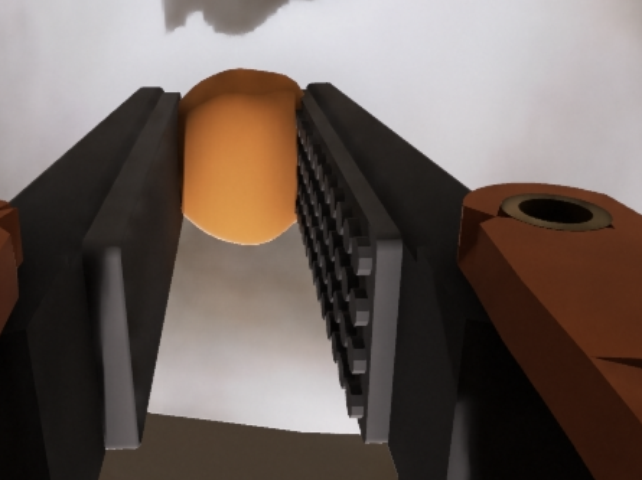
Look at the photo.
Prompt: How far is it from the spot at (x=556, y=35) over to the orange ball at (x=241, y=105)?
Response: ~3.1 in

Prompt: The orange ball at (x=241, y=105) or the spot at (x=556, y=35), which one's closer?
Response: the orange ball at (x=241, y=105)

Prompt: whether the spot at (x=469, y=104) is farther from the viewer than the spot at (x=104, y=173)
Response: yes

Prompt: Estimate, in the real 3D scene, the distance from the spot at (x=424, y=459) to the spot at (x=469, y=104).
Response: ~4.4 in

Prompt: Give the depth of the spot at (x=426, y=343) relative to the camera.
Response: ~1.7 in

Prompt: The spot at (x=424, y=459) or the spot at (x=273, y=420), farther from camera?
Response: the spot at (x=273, y=420)

